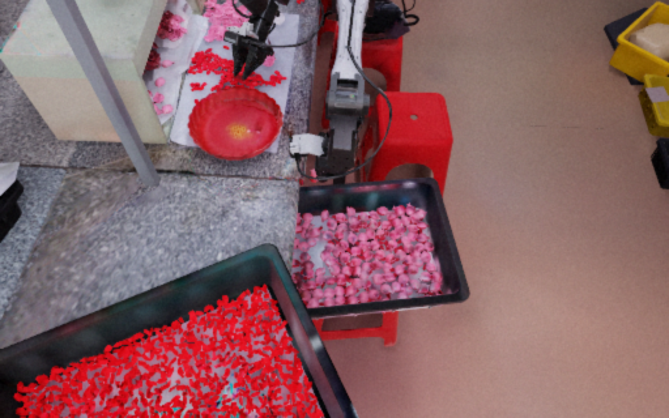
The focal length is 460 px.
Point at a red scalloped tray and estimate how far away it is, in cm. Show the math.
Pixel: (226, 127)
Edges: (188, 124), (283, 124)
Apparent span = 283 − 188 = 95 px
Actual span ≈ 25.5 cm
Distance from the camera = focal length × actual span / apparent span = 460 × 25.5 / 95 = 123.5 cm
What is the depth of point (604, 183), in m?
2.143
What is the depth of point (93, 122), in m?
1.179
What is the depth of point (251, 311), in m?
0.974
